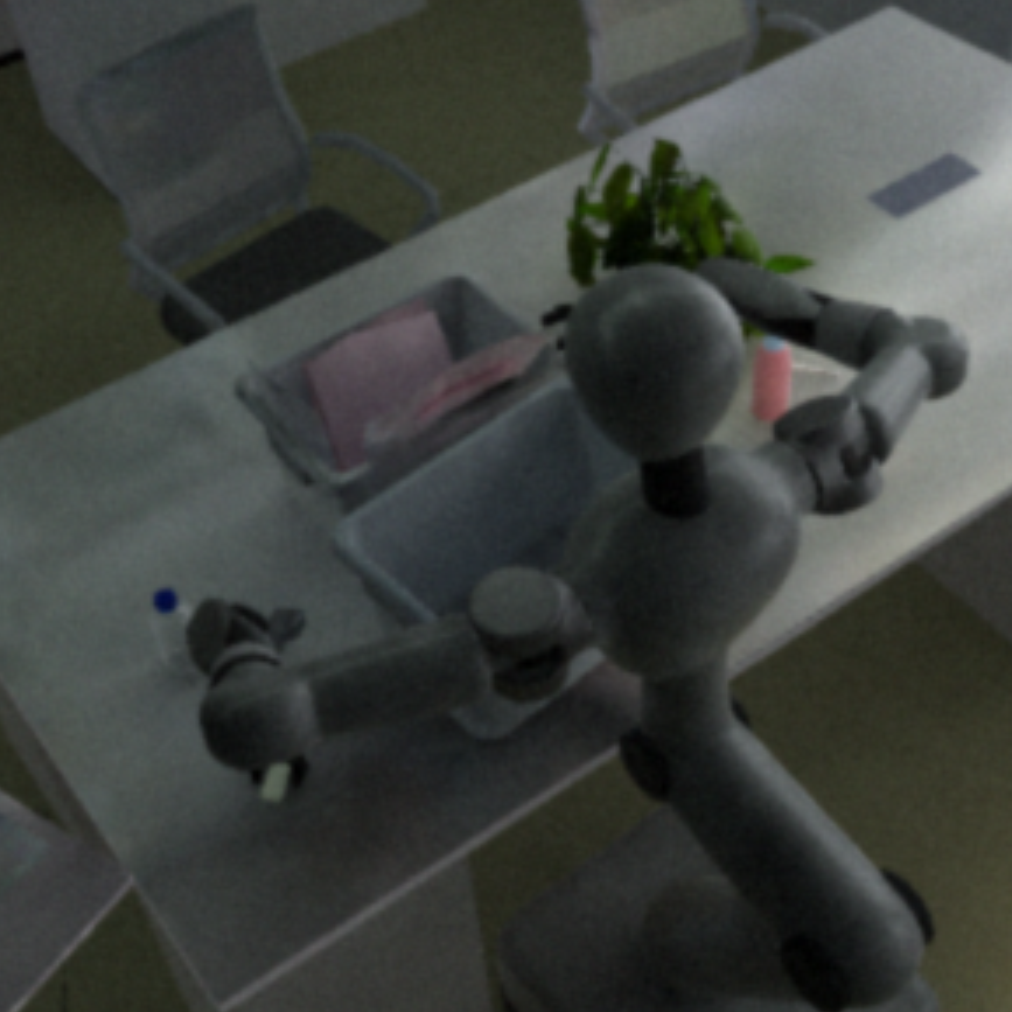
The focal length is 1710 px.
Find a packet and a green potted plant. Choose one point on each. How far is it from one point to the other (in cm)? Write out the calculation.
Packet: at (516, 358), depth ~ 245.1 cm
Green potted plant: at (635, 229), depth ~ 277.1 cm
Difference across the image ~ 30.1 cm
Depth difference = 277.1 - 245.1 = 32.0 cm
Distance = sqrt(difference across the image**2 + depth difference**2) = sqrt(30.1**2 + 32.0**2) = 43.9 cm
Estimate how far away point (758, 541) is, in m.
1.922
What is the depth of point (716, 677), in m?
2.113
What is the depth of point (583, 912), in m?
2.698
